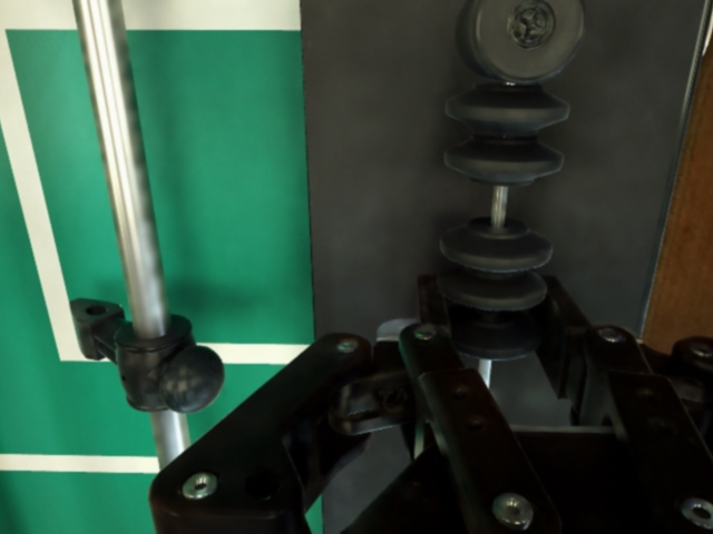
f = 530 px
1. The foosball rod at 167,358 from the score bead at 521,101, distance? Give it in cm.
About 18 cm
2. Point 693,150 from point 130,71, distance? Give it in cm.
About 108 cm
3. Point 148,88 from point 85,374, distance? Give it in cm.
About 19 cm
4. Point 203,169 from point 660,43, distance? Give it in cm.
About 22 cm
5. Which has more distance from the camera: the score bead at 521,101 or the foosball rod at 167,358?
The foosball rod
